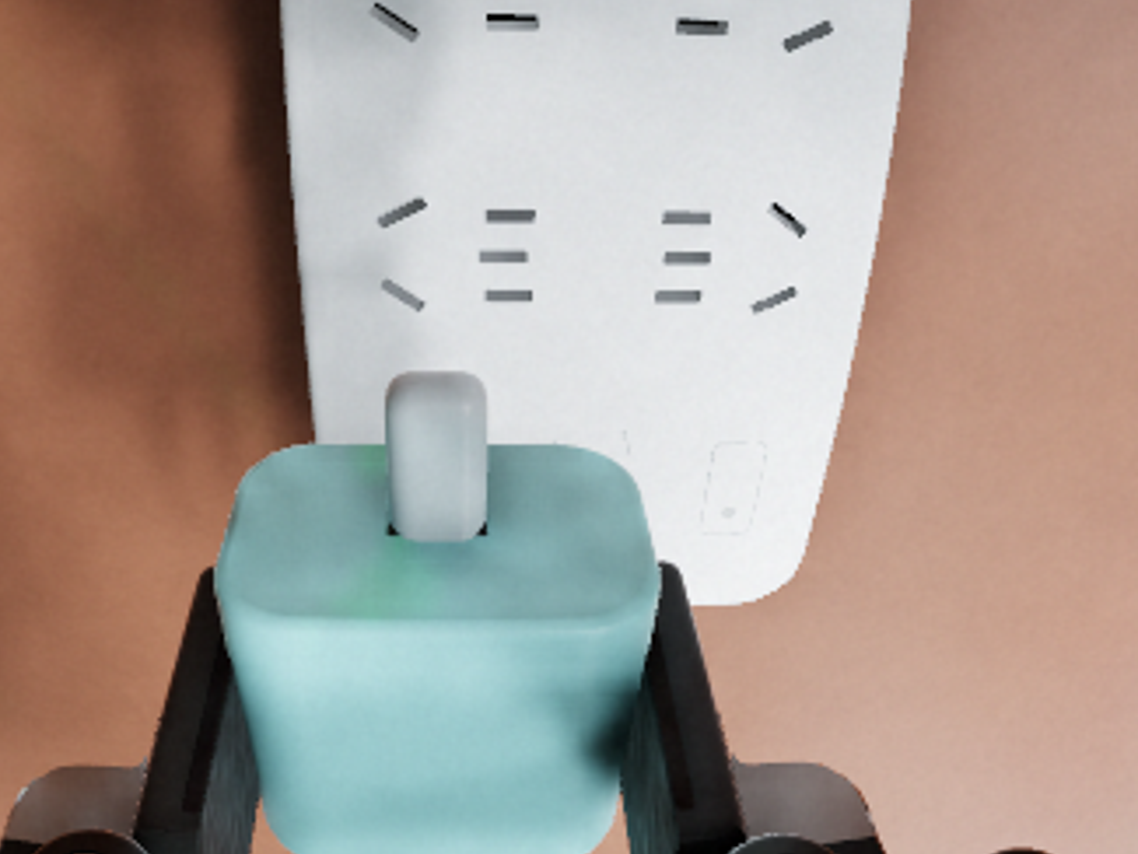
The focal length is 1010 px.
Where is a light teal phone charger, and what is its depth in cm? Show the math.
Location: (379, 617)
Edges: (221, 619), (654, 619)
Span in pixels = 654 - 221 = 433 px
Real span ~ 4.0 cm
Depth = focal length * real span / span in pixels = 1010 * 4.0 / 433 = 9.3 cm
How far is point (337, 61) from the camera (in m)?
0.133
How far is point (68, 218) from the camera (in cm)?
17.4
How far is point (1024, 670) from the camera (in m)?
0.230
